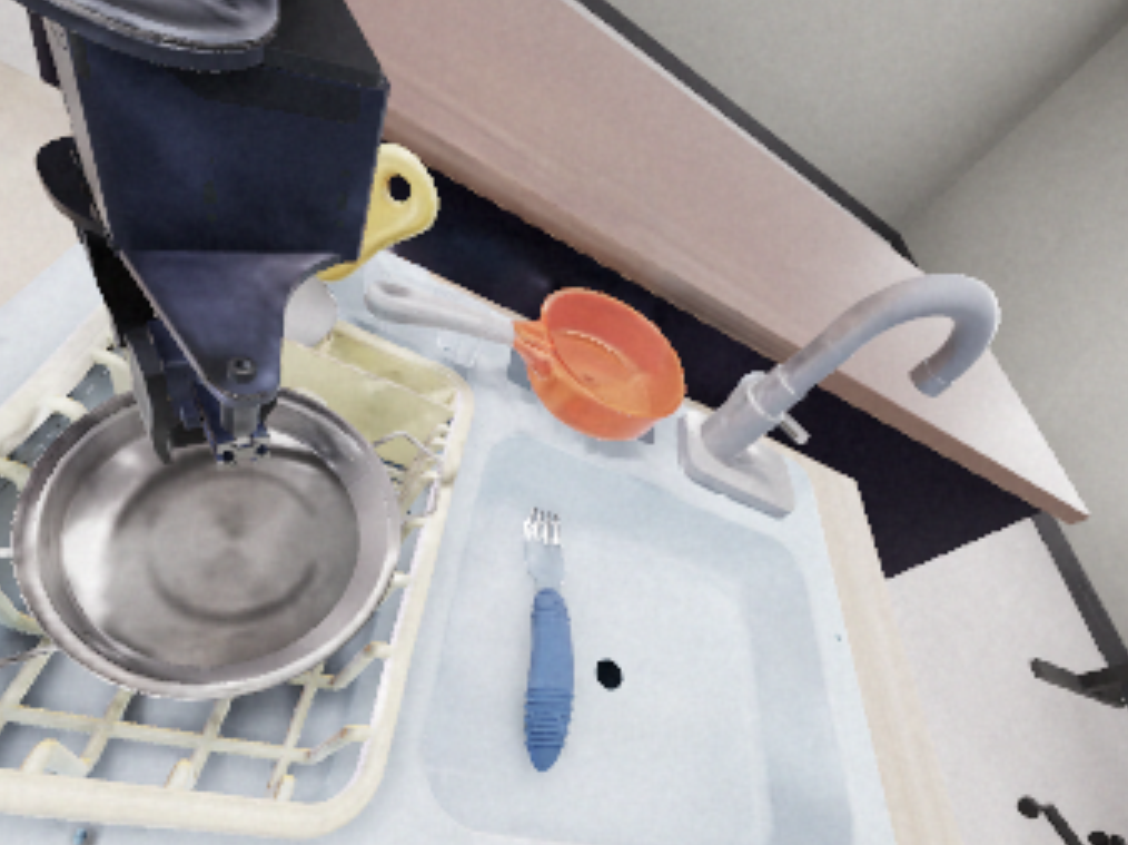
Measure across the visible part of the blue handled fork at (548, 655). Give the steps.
True size: about 13.2 cm
Edge pixels: (548, 511), (548, 768)
Size in pixels = 768 - 511 = 257 px
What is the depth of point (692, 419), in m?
0.335
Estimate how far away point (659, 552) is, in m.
0.345
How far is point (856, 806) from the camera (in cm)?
26.0
